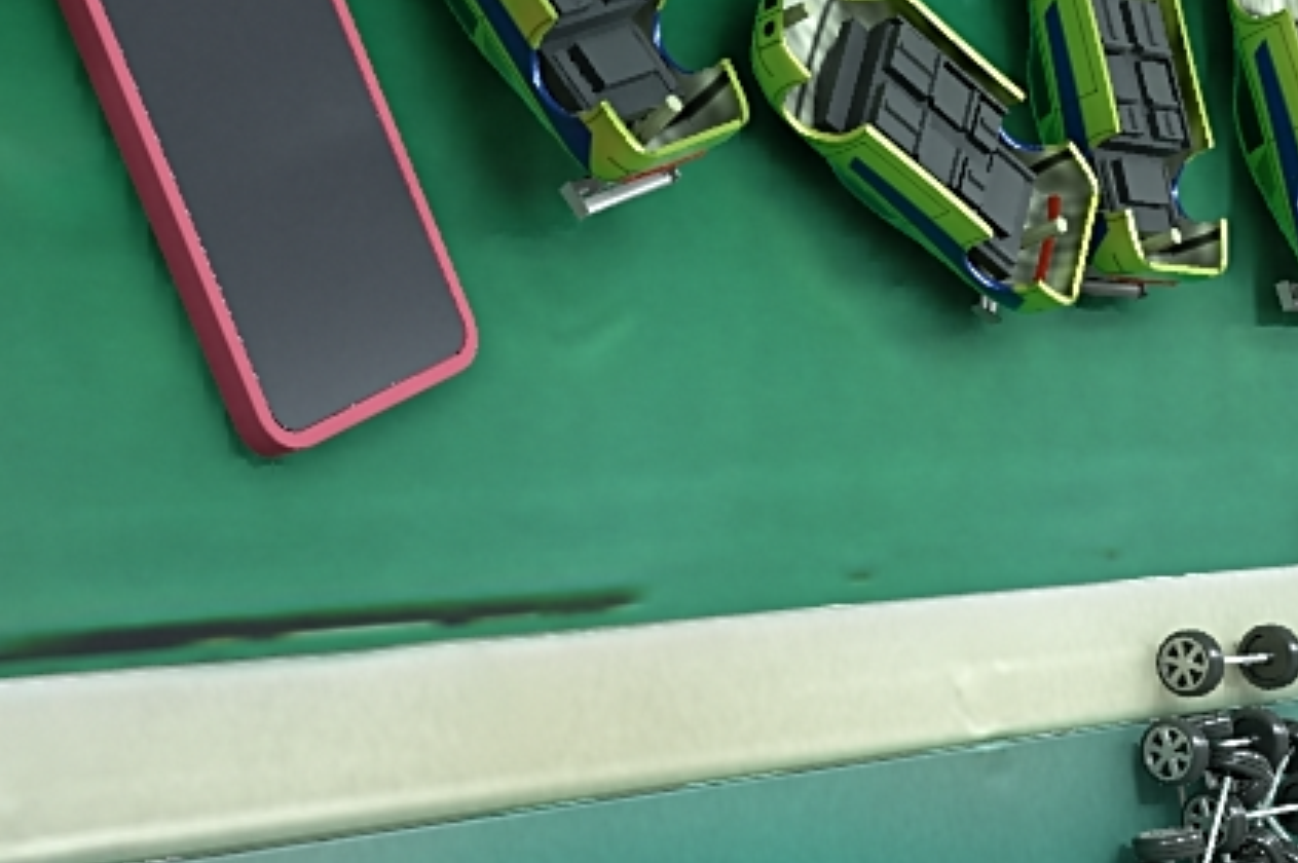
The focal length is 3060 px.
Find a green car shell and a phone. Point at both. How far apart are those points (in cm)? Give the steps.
Green car shell: pixel (880, 103), depth ≈ 87.2 cm
Phone: pixel (208, 32), depth ≈ 73.5 cm
Difference across the image ≈ 18.9 cm
Depth difference = 87.2 − 73.5 = 13.7 cm
Total distance = √(difference across the image² + depth difference²) = √(18.9² + 13.7²) = 23.3 cm
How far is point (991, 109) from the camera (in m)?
0.903
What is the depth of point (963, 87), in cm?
89.9
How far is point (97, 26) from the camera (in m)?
0.712
